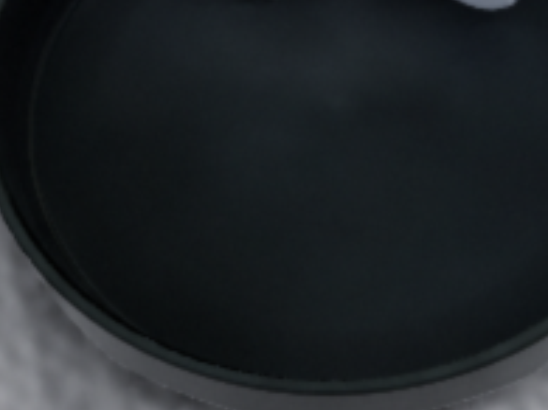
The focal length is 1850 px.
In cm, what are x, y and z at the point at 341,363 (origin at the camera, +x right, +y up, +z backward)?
(0.7, -1.8, -20.5)

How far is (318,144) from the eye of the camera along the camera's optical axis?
218 mm

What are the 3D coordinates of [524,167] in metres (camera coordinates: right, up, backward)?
(0.029, 0.004, -0.216)

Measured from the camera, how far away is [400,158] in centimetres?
21.7

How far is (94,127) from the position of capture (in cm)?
22.2

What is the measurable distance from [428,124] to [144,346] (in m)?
0.05

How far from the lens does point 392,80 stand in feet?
0.73

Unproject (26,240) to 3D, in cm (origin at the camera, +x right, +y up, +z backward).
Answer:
(-2.6, -0.4, -20.2)

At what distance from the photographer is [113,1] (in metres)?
0.23

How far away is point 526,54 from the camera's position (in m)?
0.22

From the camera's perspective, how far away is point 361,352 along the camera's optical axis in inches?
8.11

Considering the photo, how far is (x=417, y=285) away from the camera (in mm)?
209

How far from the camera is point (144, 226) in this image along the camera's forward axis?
21.5 centimetres
